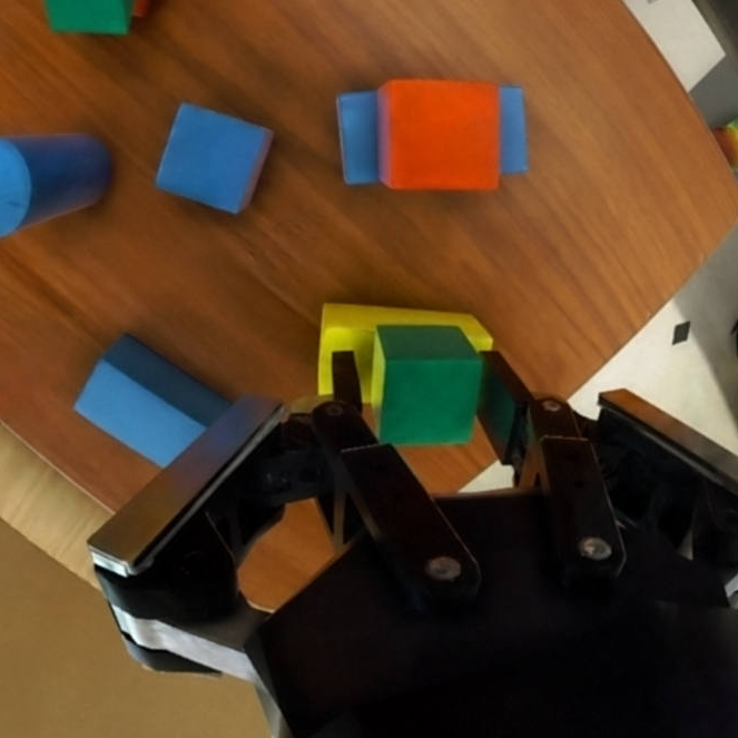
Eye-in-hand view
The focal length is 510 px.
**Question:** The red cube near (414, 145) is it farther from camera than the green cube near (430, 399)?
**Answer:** no

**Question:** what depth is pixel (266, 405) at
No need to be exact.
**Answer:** about 0.12 metres

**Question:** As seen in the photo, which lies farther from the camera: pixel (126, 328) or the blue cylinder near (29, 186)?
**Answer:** pixel (126, 328)

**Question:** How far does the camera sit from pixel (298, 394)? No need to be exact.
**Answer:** about 0.21 metres

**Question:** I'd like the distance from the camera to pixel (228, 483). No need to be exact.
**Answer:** about 0.10 metres

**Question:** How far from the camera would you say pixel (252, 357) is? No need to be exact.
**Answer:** about 0.21 metres

